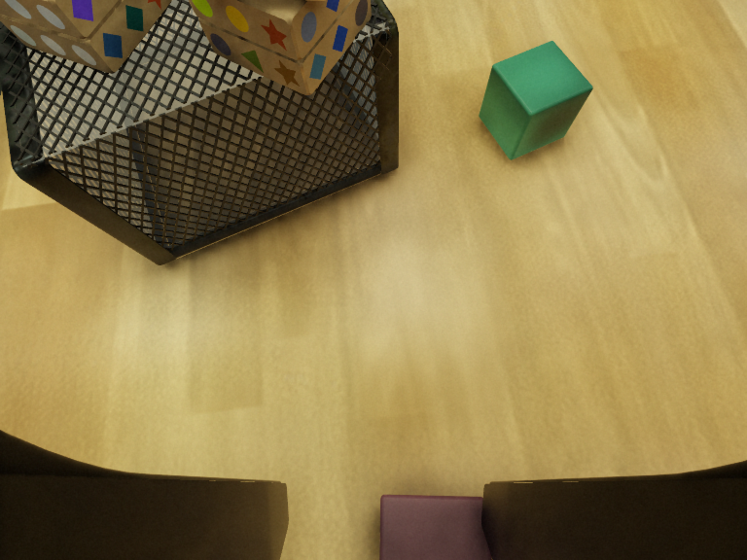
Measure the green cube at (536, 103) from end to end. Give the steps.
Physical size ≈ 3.9 cm
Edge pixels: (505, 59), (561, 138)
Size in pixels = √((561 − 505)² + (138 − 59)²) = 97 px
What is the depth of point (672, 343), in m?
0.127
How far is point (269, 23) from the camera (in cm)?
7.7
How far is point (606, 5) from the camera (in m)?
0.177
